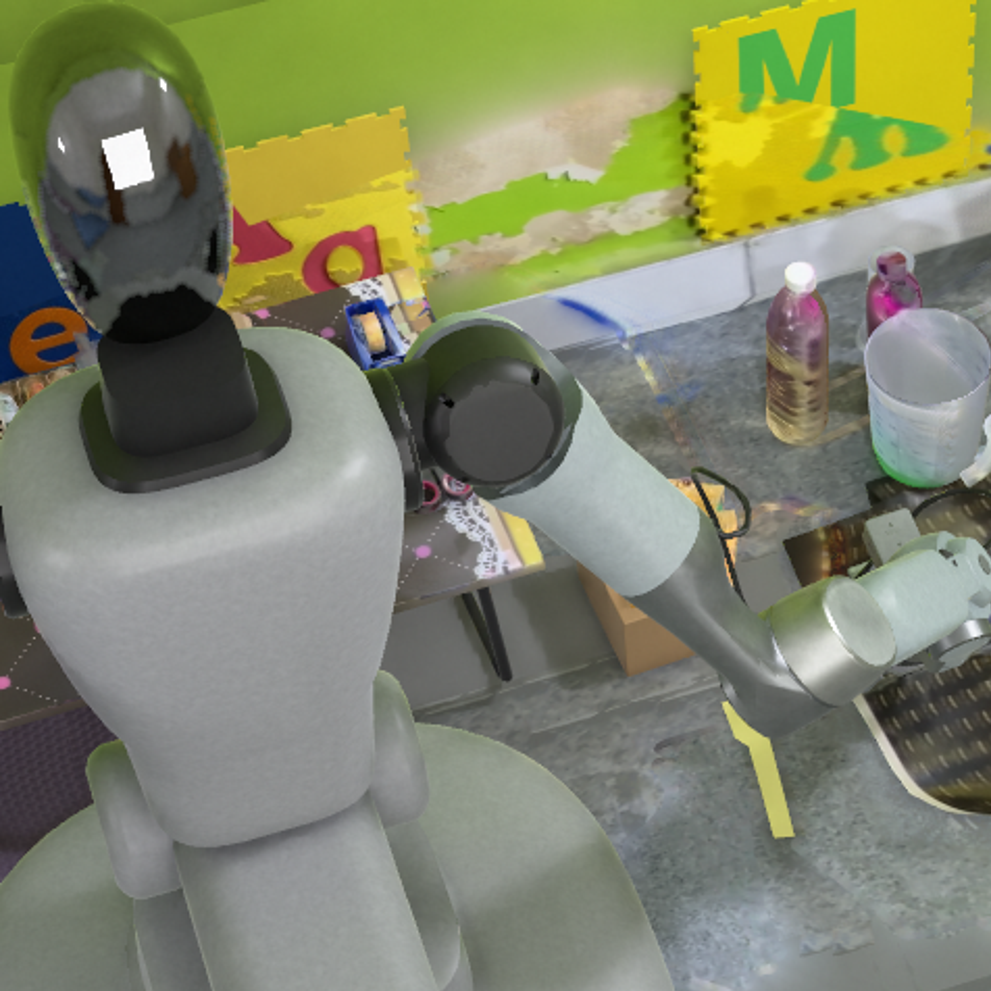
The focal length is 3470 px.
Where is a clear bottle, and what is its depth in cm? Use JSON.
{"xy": [806, 340], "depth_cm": 333.6}
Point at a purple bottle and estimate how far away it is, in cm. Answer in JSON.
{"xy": [883, 294], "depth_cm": 337.6}
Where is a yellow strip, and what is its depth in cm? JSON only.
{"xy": [775, 802], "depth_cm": 317.4}
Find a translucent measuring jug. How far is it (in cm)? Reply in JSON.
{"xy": [910, 357], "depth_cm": 342.1}
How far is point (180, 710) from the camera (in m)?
2.406
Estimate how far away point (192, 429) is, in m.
2.296
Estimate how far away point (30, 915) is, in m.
2.805
